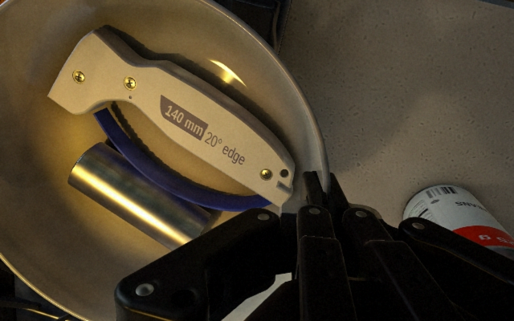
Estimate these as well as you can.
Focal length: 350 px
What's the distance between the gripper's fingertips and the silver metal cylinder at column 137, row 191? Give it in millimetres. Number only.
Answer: 100
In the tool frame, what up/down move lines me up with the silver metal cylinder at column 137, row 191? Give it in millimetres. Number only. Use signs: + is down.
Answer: 13
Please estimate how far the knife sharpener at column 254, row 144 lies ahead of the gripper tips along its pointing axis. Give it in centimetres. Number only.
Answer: 2.2
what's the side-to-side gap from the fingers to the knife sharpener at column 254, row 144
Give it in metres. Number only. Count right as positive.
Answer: -0.030
